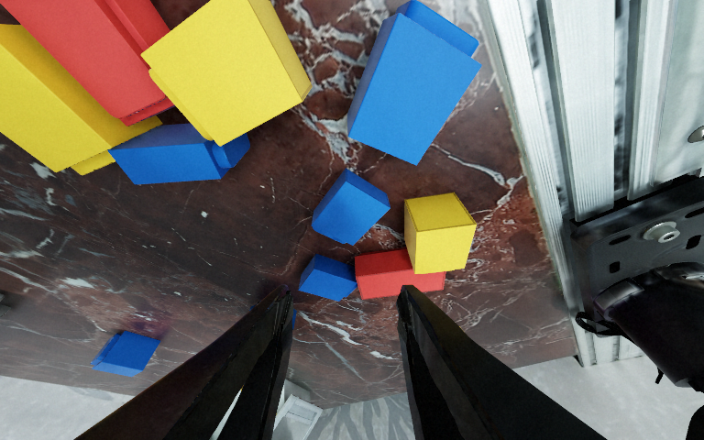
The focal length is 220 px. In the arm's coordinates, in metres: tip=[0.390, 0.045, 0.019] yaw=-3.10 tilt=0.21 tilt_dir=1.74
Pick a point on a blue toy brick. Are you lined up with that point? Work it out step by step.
Blue toy brick: at (390, 92)
Where the gripper would land: (344, 214)
Gap right in the image ≈ 0.017 m
Gap up in the image ≈ 0.066 m
Image right, in the arm's axes = (cos(yaw), sin(yaw)) = (cos(-3.10), sin(-3.10)) = (-0.999, -0.042)
Image up, in the arm's axes = (-sin(yaw), cos(yaw)) = (0.042, -0.999)
Move = gap right × image right + gap up × image up = 0.017 × (-0.999, -0.042) + 0.066 × (0.042, -0.999) = (-0.014, -0.067) m
Target = tip + move = (0.390, 0.045) + (-0.014, -0.067) = (0.376, -0.022) m
Length of the move = √((-0.014)² + (-0.067)²) = 0.068 m
Lined up (within 0.02 m)? 0.068 ≥ 0.02, so no
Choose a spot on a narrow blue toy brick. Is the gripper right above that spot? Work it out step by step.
Narrow blue toy brick: at (181, 153)
Where the gripper would land: (344, 214)
Gap right in the image ≈ -0.064 m
Gap up in the image ≈ 0.046 m
Image right, in the arm's axes = (cos(yaw), sin(yaw)) = (cos(-3.10), sin(-3.10)) = (-0.999, -0.042)
Image up, in the arm's axes = (-sin(yaw), cos(yaw)) = (0.042, -0.999)
Move = gap right × image right + gap up × image up = -0.064 × (-0.999, -0.042) + 0.046 × (0.042, -0.999) = (0.066, -0.043) m
Target = tip + move = (0.390, 0.045) + (0.066, -0.043) = (0.456, 0.002) m
Length of the move = √(0.066² + (-0.043)²) = 0.079 m
Lined up (within 0.02 m)? 0.079 ≥ 0.02, so no
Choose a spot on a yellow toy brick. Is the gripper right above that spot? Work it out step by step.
Yellow toy brick: at (441, 245)
Where the gripper would land: (344, 214)
Gap right in the image ≈ 0.055 m
Gap up in the image ≈ -0.011 m
Image right, in the arm's axes = (cos(yaw), sin(yaw)) = (cos(-3.10), sin(-3.10)) = (-0.999, -0.042)
Image up, in the arm's axes = (-sin(yaw), cos(yaw)) = (0.042, -0.999)
Move = gap right × image right + gap up × image up = 0.055 × (-0.999, -0.042) + (-0.011) × (0.042, -0.999) = (-0.055, 0.009) m
Target = tip + move = (0.390, 0.045) + (-0.055, 0.009) = (0.335, 0.054) m
Length of the move = √((-0.055)² + 0.009²) = 0.056 m
Lined up (within 0.02 m)? 0.056 ≥ 0.02, so no
